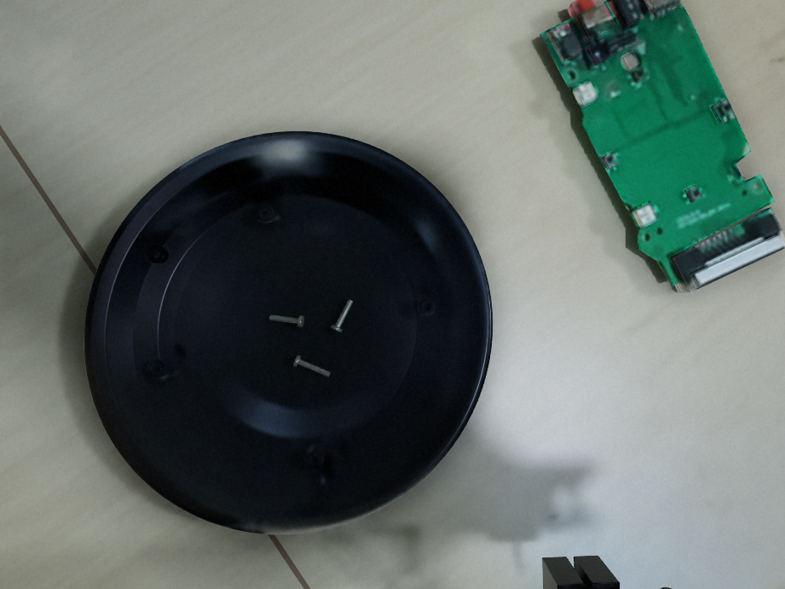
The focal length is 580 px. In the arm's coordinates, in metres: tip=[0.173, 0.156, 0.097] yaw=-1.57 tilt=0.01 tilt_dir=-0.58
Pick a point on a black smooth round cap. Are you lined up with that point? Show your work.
Black smooth round cap: at (369, 236)
Spot straight below the gripper: (538, 532)
Gap right in the image ≈ -0.064 m
Gap up in the image ≈ 0.119 m
Image right, in the arm's axes = (cos(yaw), sin(yaw)) = (cos(-1.57), sin(-1.57)) = (0.001, -1.000)
Image up, in the arm's axes = (-sin(yaw), cos(yaw)) = (1.000, 0.001)
Move = gap right × image right + gap up × image up = -0.064 × (0.001, -1.000) + 0.119 × (1.000, 0.001) = (0.119, 0.064) m
Target = tip + move = (0.173, 0.156) + (0.119, 0.064) = (0.292, 0.220) m
Distance to move = √(0.119² + 0.064²) = 0.135 m
Lined up (within 0.02 m)? 0.135 ≥ 0.02, so no
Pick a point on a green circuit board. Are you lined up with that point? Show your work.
Green circuit board: at (633, 128)
Spot straight below the gripper: (538, 532)
Gap right in the image ≈ 0.041 m
Gap up in the image ≈ 0.159 m
Image right, in the arm's axes = (cos(yaw), sin(yaw)) = (cos(-1.57), sin(-1.57)) = (0.001, -1.000)
Image up, in the arm's axes = (-sin(yaw), cos(yaw)) = (1.000, 0.001)
Move = gap right × image right + gap up × image up = 0.041 × (0.001, -1.000) + 0.159 × (1.000, 0.001) = (0.159, -0.041) m
Target = tip + move = (0.173, 0.156) + (0.159, -0.041) = (0.332, 0.115) m
Distance to move = √(0.159² + (-0.041)²) = 0.164 m
Lined up (within 0.02 m)? 0.164 ≥ 0.02, so no
